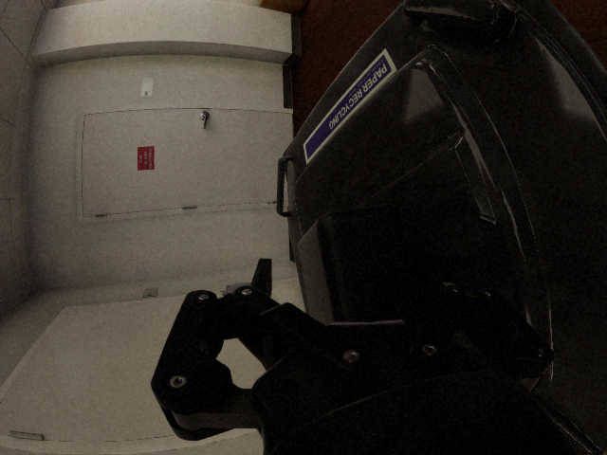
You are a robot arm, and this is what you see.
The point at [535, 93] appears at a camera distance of ten centimetres.
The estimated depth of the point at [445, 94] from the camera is fifteen centimetres.
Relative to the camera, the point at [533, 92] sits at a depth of ten centimetres.
